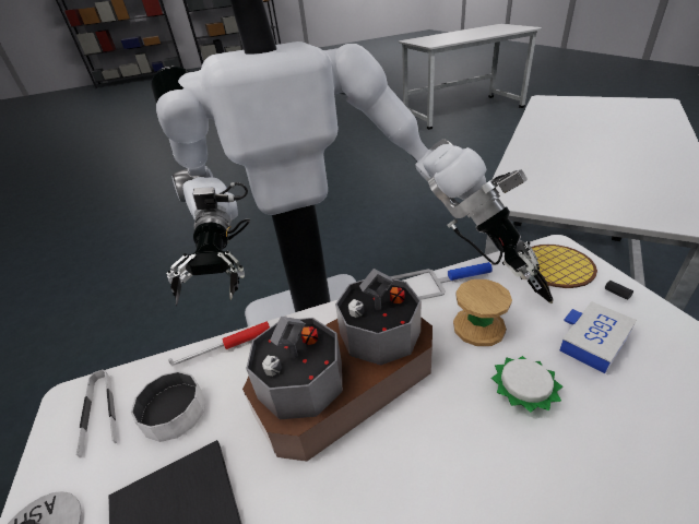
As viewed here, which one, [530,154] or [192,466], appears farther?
[530,154]

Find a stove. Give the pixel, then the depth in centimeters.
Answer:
(295, 435), 55.1 centimeters

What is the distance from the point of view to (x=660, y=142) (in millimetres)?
1385

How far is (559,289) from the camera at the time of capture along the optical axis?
839mm

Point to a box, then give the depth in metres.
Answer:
(600, 344), 0.672 metres

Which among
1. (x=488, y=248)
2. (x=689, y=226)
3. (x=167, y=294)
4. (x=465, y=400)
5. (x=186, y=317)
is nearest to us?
(x=465, y=400)

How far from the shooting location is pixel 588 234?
2202 millimetres

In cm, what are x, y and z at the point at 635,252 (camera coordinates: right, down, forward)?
(119.3, -3.9, 163.6)

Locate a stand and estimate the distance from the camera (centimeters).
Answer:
(487,323), 73.5 centimeters

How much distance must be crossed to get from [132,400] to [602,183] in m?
1.346

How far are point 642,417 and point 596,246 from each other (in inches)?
69.98

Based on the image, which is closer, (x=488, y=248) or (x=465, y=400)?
(x=465, y=400)

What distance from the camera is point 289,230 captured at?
3.656ft

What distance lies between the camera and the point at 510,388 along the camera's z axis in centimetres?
62.1

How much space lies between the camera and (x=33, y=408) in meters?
1.601

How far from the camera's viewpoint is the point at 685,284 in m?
1.047

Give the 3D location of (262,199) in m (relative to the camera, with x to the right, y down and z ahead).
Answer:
(-0.226, -0.163, 1.018)

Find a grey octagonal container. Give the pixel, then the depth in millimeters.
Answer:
(309, 368), 567 millimeters

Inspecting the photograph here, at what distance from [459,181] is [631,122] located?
129.8 centimetres

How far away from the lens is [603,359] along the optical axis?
0.653 meters

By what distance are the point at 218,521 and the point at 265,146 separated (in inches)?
28.92
